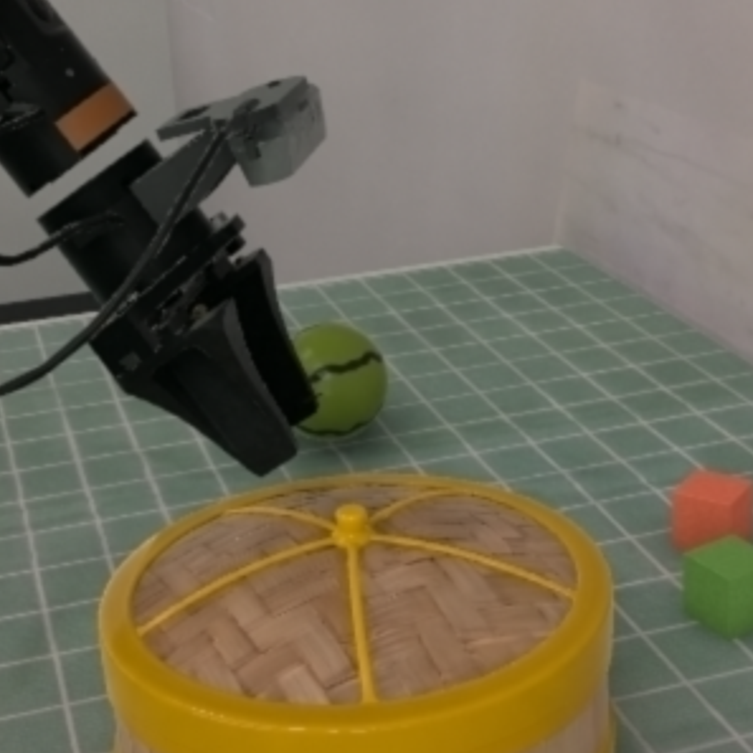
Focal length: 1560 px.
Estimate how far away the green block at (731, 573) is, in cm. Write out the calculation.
Actual size ≈ 5.4 cm
Edges: (731, 535), (731, 641)
Size in the image = 641 − 535 = 106 px
Depth = focal length × actual size ÷ size in the image = 1560 × 5.4 ÷ 106 = 79.5 cm
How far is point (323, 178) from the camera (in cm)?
229.3
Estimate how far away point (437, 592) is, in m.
0.633
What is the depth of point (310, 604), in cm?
62.7
